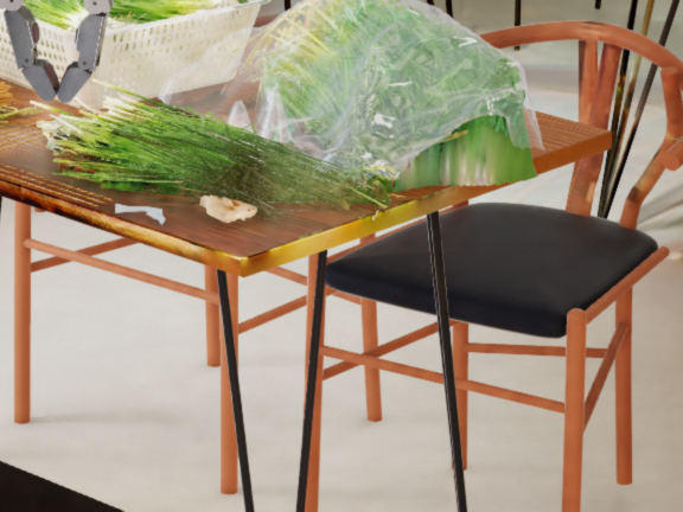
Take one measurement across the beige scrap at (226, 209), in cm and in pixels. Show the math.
Physical size ≈ 6.9 cm
Edge pixels: (200, 203), (252, 216)
Size in pixels = √((252 - 200)² + (216 - 203)²) = 54 px
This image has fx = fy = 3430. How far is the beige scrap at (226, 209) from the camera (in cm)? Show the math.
Distance from the camera = focal length · physical size / size in pixels = 3430 · 6.9 / 54 = 438.3 cm
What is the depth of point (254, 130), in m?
4.376
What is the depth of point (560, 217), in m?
5.121
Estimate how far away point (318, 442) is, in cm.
505.3
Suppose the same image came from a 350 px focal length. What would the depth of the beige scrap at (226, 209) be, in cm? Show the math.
Distance from the camera = focal length · physical size / size in pixels = 350 · 6.9 / 54 = 44.7 cm
